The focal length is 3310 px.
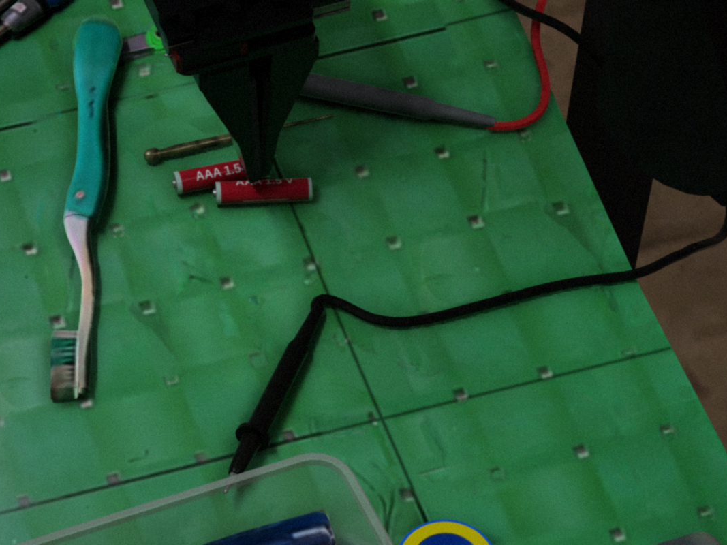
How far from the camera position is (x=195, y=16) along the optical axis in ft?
4.47

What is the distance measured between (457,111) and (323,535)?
0.25 metres

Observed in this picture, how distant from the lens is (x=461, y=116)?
147.9 cm

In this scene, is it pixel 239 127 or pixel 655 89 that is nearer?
pixel 655 89

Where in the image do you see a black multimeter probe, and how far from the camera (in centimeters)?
(279, 383), 137.8 centimeters

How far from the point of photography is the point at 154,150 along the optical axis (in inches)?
57.40

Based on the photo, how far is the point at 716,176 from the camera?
1.22 m

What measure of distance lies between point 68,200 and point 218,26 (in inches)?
4.71

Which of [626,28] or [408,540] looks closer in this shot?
[626,28]

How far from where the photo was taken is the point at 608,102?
122.4 cm

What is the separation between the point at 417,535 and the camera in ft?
4.35

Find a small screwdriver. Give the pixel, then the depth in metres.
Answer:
(217,140), 1.466 metres

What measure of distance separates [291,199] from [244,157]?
0.131ft

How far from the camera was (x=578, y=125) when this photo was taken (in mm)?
1940

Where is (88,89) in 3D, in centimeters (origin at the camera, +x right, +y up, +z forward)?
(-12.2, 8.1, 146.6)

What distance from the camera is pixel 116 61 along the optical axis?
148.0cm

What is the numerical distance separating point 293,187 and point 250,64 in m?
0.07

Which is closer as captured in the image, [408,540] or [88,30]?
[408,540]

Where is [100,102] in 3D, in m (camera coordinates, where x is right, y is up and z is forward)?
(-0.116, 0.075, 1.464)

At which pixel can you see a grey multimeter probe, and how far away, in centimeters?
(385, 97), 147.9 centimeters

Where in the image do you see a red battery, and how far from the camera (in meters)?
[267,192], 1.444 meters
